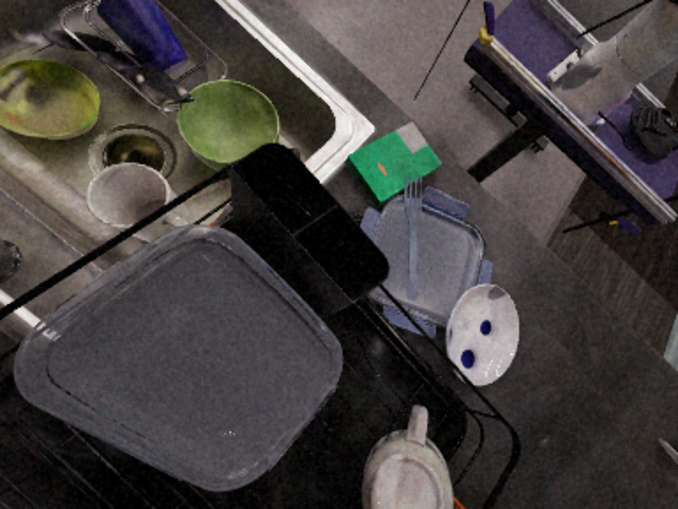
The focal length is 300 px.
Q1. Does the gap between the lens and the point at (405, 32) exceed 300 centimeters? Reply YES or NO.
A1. NO.

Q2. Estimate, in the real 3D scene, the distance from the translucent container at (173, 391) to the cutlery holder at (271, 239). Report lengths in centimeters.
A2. Looks like 14.0 centimeters.

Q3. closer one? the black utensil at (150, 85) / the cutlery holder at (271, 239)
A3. The cutlery holder sits closer.

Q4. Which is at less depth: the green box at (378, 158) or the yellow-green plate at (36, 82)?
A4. Going with the green box.

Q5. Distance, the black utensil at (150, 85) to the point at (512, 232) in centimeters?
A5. About 60.2 centimeters, straight-line.

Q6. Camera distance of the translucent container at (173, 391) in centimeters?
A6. Estimated at 24.7 centimeters.

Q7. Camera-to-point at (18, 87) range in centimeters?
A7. The camera is 50.9 centimeters from the point at (18, 87).

